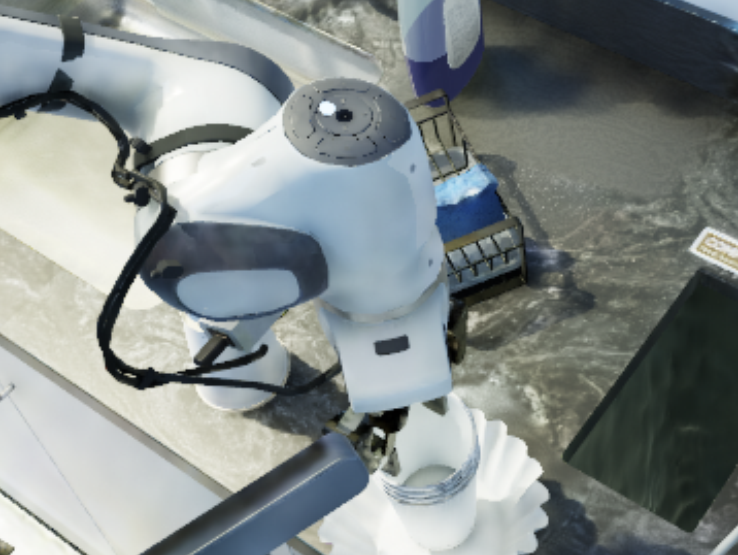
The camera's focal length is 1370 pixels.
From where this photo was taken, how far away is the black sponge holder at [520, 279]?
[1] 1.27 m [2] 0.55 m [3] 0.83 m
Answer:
1
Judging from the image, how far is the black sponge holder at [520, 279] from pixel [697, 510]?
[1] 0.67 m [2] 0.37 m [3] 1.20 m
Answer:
1
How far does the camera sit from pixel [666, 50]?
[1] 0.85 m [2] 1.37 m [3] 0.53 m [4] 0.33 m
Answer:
2
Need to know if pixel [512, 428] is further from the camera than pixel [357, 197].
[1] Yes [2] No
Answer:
1
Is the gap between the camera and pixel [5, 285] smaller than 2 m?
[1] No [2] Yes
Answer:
2
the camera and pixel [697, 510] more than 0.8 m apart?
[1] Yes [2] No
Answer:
1
